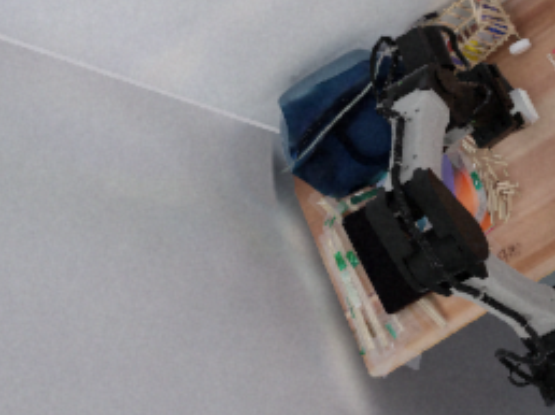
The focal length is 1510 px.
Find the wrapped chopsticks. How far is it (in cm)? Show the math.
Location: (345, 278)
Endpoints: (324, 232), (375, 358)
Apparent span = sqrt((375 - 324)^2 + (358 - 232)^2) = 136 px
Real span: about 21.3 cm
Depth = focal length * real span / apparent span = 1510 * 21.3 / 136 = 236.5 cm
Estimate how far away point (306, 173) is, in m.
2.180
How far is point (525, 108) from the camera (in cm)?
210.8
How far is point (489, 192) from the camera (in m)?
2.157
